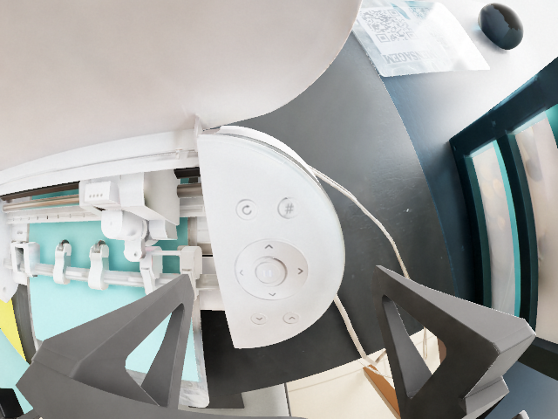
sideways move needed to align with the beige cable at (357, 343)? Right: 0.066 metres
fingers to point (124, 98) how far 0.117 metres
fingertips to the clear sleeve, forward component along the gripper's pointing direction only? 0.240 metres
How far must the end effector move forward until its tips are level with the beige cable at (357, 343)? 0.031 metres
what's the side-to-side gap from the fingers to the clear sleeve Right: 0.175 metres
Should the arm shift up or down, in the image from its camera, to be aimed at the beige cable at (357, 343)? Down
Relative to where the hand is now, is point (372, 184) left or right? Right
